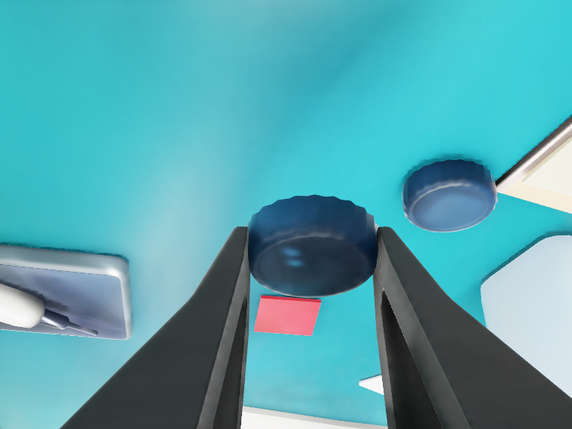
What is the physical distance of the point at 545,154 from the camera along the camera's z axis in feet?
0.664

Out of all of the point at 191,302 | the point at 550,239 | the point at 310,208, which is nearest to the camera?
the point at 191,302

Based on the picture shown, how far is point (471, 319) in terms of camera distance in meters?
0.102

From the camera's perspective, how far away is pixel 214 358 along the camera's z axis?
0.303 ft

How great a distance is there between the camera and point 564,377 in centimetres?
22.0

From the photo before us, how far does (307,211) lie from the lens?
0.438 feet

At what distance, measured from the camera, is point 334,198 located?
136 millimetres

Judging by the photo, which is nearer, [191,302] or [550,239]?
[191,302]

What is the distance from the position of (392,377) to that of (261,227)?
0.043 meters

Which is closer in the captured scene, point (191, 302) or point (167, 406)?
point (167, 406)

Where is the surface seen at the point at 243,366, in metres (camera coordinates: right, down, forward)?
(-0.009, 0.033, 0.134)

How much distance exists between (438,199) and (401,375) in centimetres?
9.4

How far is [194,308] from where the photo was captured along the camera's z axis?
106 millimetres

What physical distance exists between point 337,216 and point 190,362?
2.11 inches

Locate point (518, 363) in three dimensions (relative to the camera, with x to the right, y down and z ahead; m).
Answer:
(0.035, 0.022, 0.091)

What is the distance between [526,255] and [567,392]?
0.058m

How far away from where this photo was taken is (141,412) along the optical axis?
81mm
